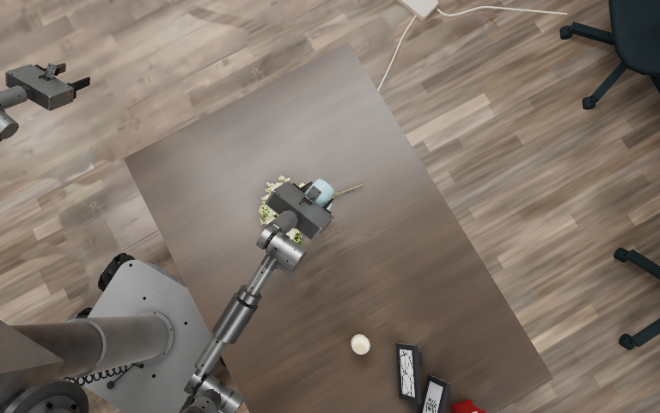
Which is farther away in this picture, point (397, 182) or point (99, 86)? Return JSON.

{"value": "point (99, 86)"}

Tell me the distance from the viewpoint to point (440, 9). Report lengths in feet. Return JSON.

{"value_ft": 8.3}

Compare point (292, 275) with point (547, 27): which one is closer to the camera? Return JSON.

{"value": "point (292, 275)"}

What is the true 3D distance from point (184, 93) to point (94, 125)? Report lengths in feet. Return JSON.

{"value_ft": 1.4}

